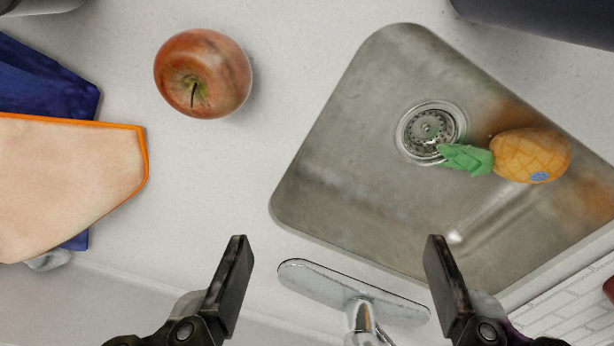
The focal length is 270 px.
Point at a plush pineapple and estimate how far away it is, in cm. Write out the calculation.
Pixel: (516, 161)
Edges: (502, 132), (502, 176)
Apparent size = 176 - 132 = 44 px
True size ≈ 6.5 cm
Depth = focal length × true size / apparent size = 270 × 6.5 / 44 = 39.9 cm
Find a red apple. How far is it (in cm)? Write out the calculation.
Pixel: (198, 61)
Edges: (202, 27), (202, 119)
Apparent size = 119 - 27 = 92 px
True size ≈ 6.3 cm
Depth = focal length × true size / apparent size = 270 × 6.3 / 92 = 18.5 cm
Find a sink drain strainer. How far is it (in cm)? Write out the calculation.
Pixel: (420, 134)
Edges: (408, 148), (449, 115)
Apparent size = √((449 - 408)² + (148 - 115)²) = 53 px
True size ≈ 8.2 cm
Depth = focal length × true size / apparent size = 270 × 8.2 / 53 = 41.8 cm
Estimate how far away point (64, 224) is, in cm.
25.9
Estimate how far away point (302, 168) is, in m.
0.456
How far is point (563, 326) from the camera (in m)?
0.438
